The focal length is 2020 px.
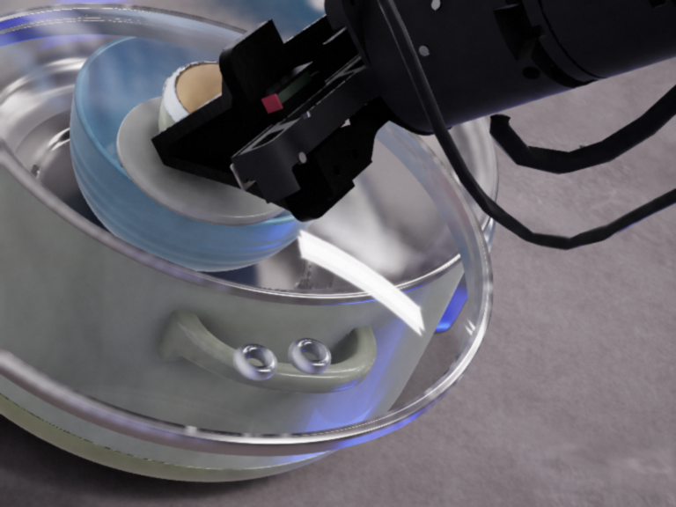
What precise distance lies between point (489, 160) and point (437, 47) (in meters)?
0.24

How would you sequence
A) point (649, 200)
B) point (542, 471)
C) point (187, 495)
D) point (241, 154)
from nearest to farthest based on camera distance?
point (241, 154), point (187, 495), point (542, 471), point (649, 200)

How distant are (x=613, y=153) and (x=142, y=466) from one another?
25.4cm

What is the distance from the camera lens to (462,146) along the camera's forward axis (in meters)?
0.87

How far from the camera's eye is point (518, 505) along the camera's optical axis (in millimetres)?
907

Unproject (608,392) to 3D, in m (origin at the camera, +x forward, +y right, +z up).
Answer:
(0.986, 0.132, -0.068)

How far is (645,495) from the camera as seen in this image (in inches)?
37.09

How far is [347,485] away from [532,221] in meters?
0.24

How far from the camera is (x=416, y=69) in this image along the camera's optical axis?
57.9 cm

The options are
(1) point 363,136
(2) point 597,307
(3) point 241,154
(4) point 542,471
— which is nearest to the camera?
(3) point 241,154

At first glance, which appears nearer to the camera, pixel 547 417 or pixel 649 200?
pixel 547 417

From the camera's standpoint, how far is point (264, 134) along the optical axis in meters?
0.62

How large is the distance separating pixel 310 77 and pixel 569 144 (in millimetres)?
507

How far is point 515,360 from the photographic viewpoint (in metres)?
0.98

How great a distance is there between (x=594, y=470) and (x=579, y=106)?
28.5cm

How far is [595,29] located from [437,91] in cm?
6.1

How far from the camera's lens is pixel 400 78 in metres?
0.63

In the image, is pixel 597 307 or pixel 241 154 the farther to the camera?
pixel 597 307

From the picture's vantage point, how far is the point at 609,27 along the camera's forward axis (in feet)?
1.94

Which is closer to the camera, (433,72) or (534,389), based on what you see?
(433,72)

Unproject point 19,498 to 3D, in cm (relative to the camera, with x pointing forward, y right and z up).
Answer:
(80.7, -12.7, -9.8)

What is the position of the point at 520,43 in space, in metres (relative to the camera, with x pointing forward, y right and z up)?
(0.615, 0.056, 0.064)

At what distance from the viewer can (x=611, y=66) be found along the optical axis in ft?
1.99
